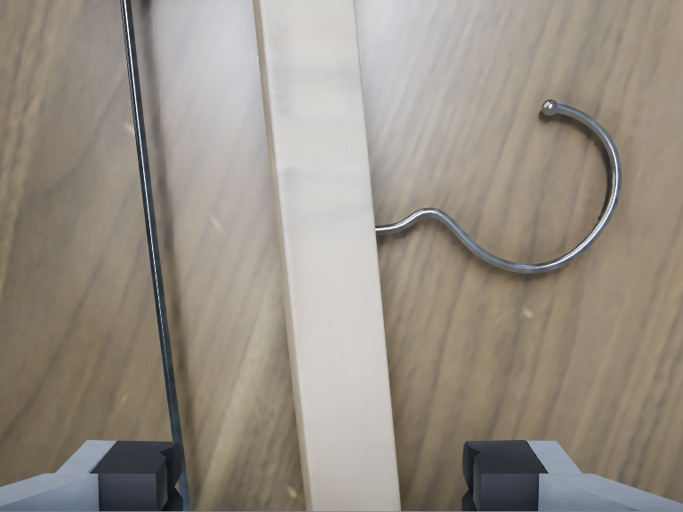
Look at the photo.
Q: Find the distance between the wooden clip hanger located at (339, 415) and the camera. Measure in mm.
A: Roughly 232 mm from the viewpoint.
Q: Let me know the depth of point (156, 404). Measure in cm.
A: That's 25.0 cm.
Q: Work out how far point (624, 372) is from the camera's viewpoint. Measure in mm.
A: About 248 mm.
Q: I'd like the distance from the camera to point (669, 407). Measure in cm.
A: Point (669, 407) sits about 24.9 cm away.
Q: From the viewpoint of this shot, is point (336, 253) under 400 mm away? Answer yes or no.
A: yes
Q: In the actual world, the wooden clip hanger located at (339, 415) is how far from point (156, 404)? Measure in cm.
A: 6.0 cm or so.
